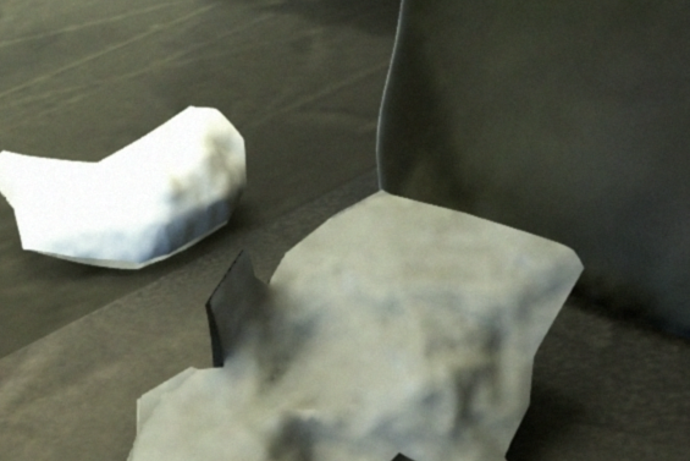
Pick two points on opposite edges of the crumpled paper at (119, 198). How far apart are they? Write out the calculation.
Real size ~ 13.7 cm
Edge pixels: (17, 223), (245, 168)
Apparent size = sqrt((245 - 17)**2 + (223 - 168)**2) = 235 px
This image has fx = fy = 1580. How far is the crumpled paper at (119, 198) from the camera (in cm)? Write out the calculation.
Distance = focal length * real size / apparent size = 1580 * 13.7 / 235 = 92.1 cm
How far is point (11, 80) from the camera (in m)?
1.297
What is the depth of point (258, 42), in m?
1.232
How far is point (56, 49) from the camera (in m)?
1.347
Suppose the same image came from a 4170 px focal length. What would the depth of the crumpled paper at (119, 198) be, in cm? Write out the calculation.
Distance = focal length * real size / apparent size = 4170 * 13.7 / 235 = 243.1 cm
